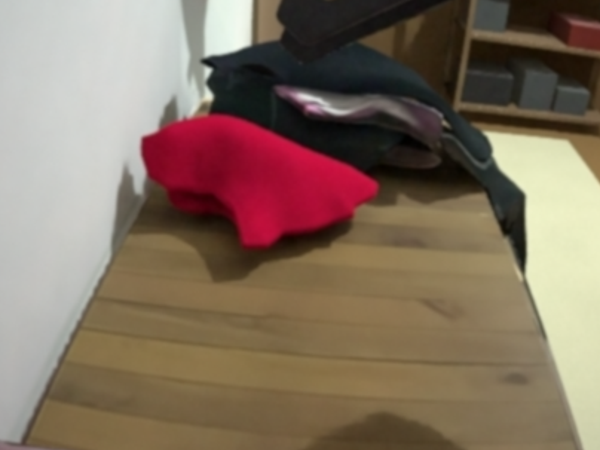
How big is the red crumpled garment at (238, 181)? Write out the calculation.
Actual span: about 26.5 cm
Edges: (141, 139), (332, 223)
Span in the image = sqrt((332 - 141)^2 + (223 - 139)^2) = 209 px
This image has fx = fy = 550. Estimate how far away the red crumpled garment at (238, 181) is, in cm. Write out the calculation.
Depth = focal length * actual span / span in the image = 550 * 26.5 / 209 = 69.7 cm
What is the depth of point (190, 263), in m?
0.63
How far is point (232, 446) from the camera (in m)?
0.42
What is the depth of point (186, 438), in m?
0.42
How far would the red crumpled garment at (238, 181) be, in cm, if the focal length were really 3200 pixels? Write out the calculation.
Depth = focal length * actual span / span in the image = 3200 * 26.5 / 209 = 405.7 cm
